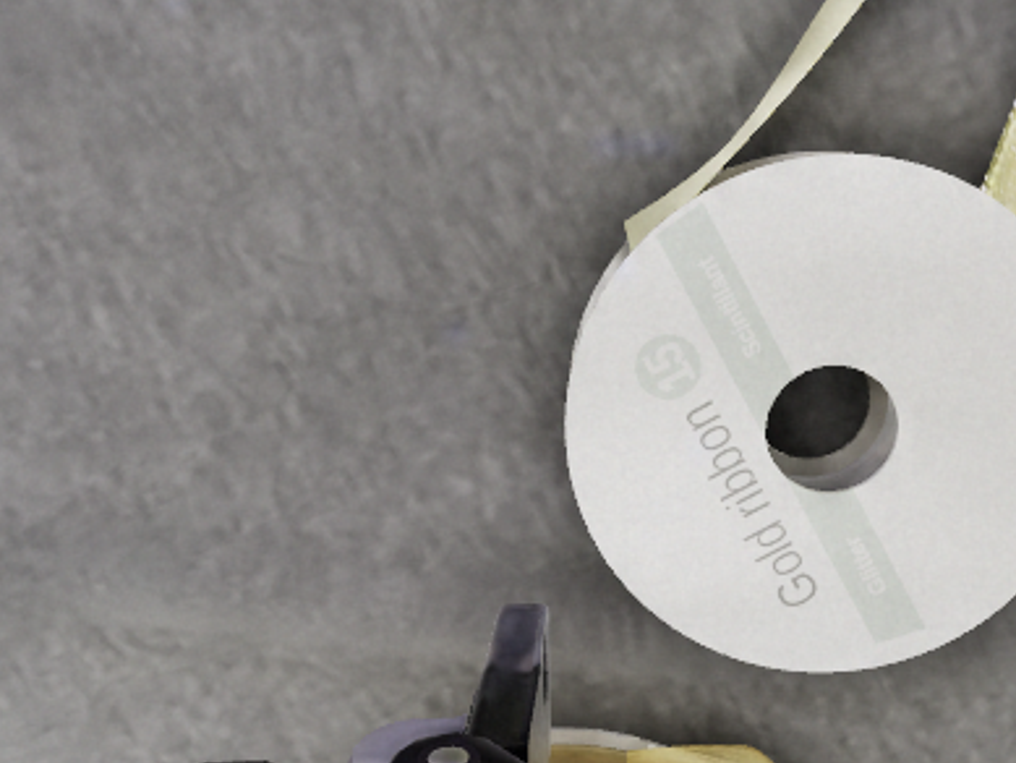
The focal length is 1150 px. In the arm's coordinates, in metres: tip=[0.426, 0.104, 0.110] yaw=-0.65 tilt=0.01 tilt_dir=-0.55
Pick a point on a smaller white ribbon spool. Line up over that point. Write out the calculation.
Smaller white ribbon spool: pixel (685, 497)
Where the gripper would land: (833, 595)
Offset right in the image ~ -0.024 m
Offset up in the image ~ 0.015 m
Image right, in the arm's axes = (cos(yaw), sin(yaw)) = (cos(-0.65), sin(-0.65)) = (0.796, -0.605)
Image up, in the arm's axes = (-sin(yaw), cos(yaw)) = (0.605, 0.796)
Move = offset right * image right + offset up * image up = -0.024 * (0.796, -0.605) + 0.015 * (0.605, 0.796) = (-0.010, 0.026) m
Goal = tip + move = (0.426, 0.104) + (-0.010, 0.026) = (0.416, 0.130) m
Distance to move = sqrt((-0.010)**2 + 0.026**2) = 0.028 m
Lined up already (within 0.02 m)? 0.028 >= 0.02, so no
